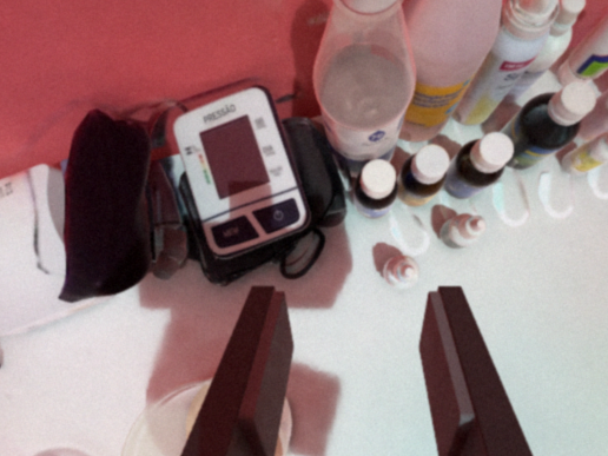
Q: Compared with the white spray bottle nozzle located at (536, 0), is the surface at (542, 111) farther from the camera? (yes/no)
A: yes
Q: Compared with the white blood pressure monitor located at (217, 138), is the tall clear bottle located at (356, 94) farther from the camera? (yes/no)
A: no
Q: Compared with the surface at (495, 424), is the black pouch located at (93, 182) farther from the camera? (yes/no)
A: yes
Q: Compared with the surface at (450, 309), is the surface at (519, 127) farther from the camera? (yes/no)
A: yes
